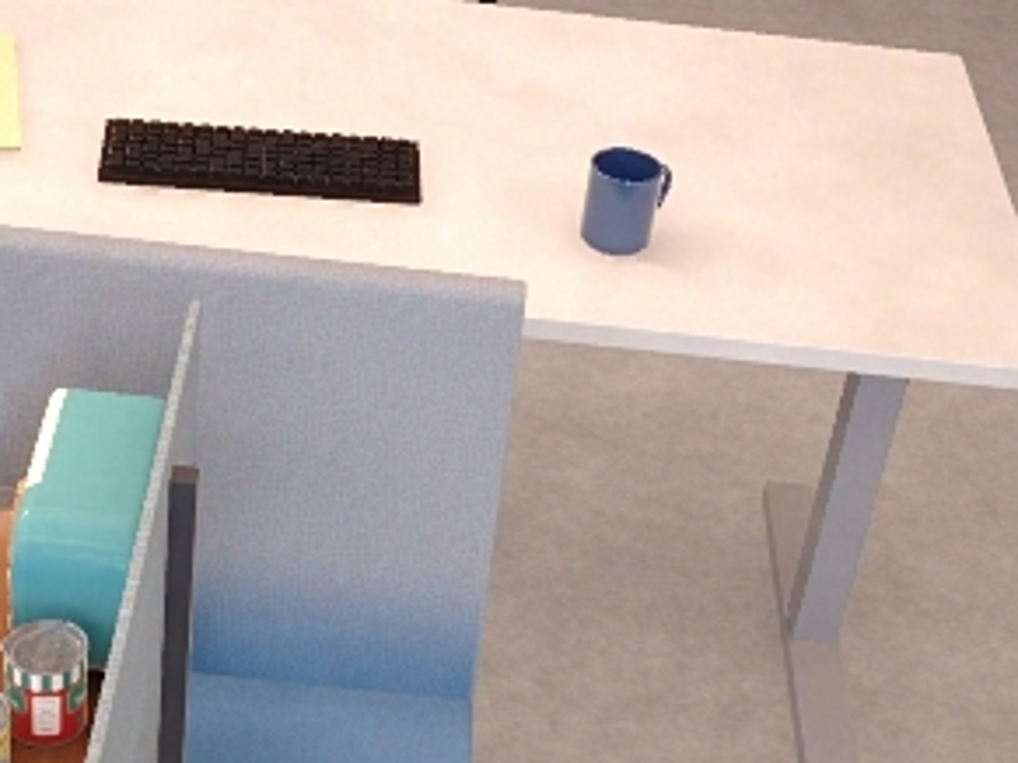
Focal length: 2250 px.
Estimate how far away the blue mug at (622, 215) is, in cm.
252.3
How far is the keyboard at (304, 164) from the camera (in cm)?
251.2
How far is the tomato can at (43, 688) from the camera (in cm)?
179.3
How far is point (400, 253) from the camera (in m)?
2.423
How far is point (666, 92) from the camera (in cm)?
279.6
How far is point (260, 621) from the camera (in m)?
2.171
